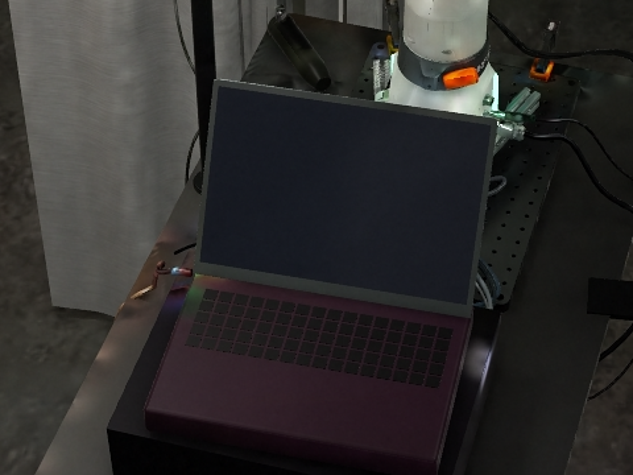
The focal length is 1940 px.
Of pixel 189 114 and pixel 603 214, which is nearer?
pixel 603 214

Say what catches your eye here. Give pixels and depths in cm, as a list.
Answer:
- laptop (371,289): 230.8 cm

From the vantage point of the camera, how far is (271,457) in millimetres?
2205

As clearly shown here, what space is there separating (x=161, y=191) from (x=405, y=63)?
3.283ft

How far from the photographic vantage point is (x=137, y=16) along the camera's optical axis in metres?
3.199

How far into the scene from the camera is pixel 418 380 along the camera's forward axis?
222.6 centimetres

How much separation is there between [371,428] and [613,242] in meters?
0.547

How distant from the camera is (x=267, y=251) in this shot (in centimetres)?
232.5

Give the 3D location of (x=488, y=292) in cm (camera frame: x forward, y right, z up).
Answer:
(246.3, 21.8, -6.9)

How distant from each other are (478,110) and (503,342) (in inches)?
13.31

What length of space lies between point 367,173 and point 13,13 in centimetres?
116.0

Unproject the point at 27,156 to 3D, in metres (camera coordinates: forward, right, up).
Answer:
(4.068, -0.608, 0.170)

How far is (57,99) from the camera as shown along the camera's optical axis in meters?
3.365

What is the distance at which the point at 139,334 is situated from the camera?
96.91 inches

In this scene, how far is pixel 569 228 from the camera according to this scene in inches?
101.64

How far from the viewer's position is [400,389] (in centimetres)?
221.8

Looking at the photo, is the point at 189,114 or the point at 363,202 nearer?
the point at 363,202

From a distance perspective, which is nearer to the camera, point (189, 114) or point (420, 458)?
point (420, 458)
